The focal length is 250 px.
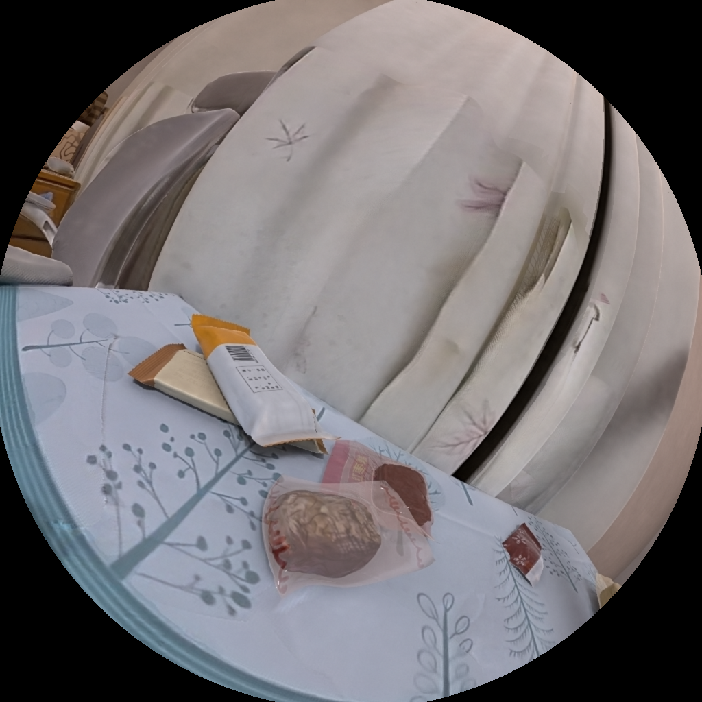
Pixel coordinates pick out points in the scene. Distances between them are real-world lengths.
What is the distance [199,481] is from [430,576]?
0.132m

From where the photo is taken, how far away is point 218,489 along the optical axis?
0.089 metres

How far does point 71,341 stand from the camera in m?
0.084

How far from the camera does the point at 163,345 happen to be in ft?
0.515

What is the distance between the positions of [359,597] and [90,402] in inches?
6.10

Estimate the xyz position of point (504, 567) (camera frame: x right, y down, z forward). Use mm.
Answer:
(118, 166, 111)

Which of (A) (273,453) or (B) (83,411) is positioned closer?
(B) (83,411)

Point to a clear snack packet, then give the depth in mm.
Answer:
(335, 546), 73 mm

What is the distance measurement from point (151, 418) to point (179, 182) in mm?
331

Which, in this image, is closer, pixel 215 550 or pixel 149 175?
pixel 215 550

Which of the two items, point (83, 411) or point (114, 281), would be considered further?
point (114, 281)

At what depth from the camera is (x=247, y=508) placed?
0.294 feet

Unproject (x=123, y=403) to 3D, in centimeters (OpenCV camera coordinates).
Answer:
(-11.9, 2.8, 8.9)

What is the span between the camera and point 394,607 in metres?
0.068

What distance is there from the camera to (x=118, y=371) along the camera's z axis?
10.2cm

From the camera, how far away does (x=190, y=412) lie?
121 millimetres

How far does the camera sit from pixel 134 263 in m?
0.253

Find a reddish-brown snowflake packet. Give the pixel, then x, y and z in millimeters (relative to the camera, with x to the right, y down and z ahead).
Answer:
(516,548), at (144, 172, 132)

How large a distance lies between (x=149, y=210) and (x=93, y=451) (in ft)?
0.934
